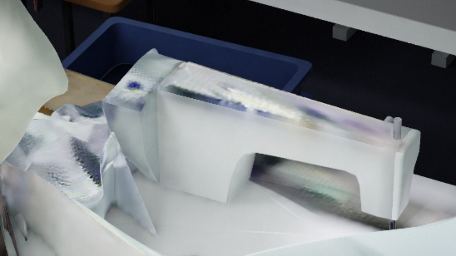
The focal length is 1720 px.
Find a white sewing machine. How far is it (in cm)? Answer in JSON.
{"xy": [177, 115], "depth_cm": 333.2}
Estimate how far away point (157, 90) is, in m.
3.325
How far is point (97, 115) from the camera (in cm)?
355.4
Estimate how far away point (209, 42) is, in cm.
427.9
